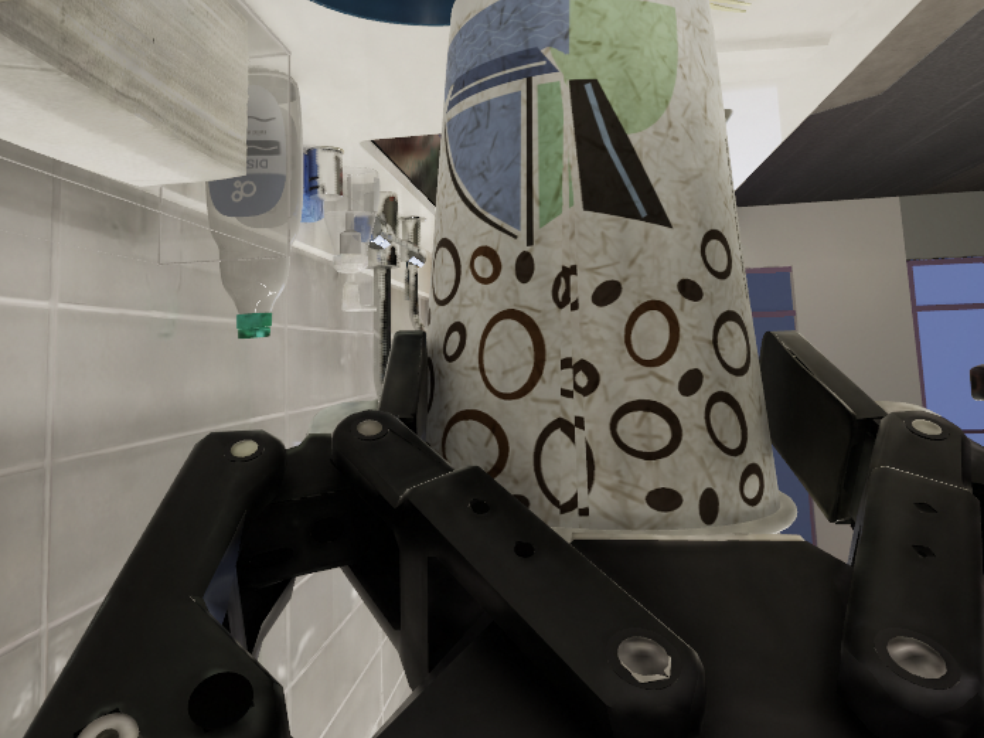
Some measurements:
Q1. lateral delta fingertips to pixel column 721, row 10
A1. 165 millimeters to the right

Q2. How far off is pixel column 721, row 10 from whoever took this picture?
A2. 531 millimeters

